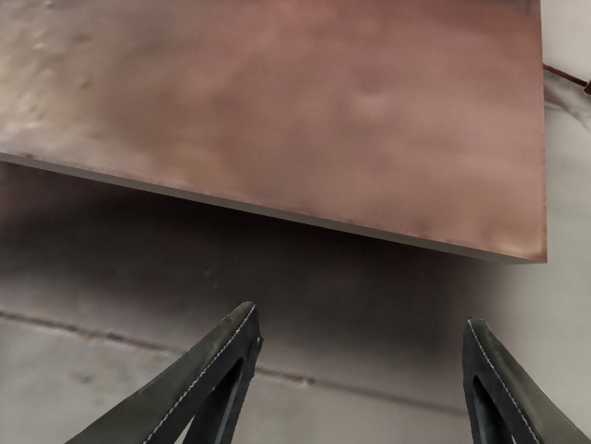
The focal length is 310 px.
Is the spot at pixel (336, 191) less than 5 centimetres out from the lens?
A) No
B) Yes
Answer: A
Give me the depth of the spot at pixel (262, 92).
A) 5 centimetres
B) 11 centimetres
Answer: B
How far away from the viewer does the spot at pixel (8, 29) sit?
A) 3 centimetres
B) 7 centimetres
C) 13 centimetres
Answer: C
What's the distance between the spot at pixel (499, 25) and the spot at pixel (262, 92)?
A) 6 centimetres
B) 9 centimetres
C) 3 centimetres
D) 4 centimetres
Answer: B
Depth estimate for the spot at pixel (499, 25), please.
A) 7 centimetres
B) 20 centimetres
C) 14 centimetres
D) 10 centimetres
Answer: D
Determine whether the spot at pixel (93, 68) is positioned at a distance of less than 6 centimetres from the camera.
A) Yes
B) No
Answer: B
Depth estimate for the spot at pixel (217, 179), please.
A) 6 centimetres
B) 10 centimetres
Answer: B
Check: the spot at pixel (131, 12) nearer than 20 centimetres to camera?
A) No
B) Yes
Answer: B
